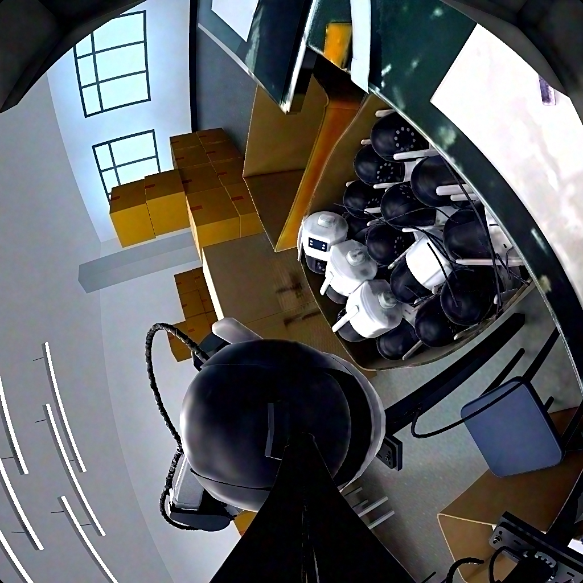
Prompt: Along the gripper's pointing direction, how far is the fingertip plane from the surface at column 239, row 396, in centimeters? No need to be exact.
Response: 3 centimeters along the approach axis.

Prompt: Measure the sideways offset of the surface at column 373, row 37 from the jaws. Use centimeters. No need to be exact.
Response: Probably 11 centimeters right.

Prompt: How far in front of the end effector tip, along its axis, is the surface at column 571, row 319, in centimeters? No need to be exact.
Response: About 7 centimeters along the axis.

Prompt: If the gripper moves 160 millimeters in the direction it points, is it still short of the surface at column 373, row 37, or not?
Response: Yes.

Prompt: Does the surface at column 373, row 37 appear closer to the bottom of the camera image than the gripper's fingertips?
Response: No.

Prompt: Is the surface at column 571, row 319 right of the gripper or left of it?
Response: Right.

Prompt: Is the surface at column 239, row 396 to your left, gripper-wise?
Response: Yes.

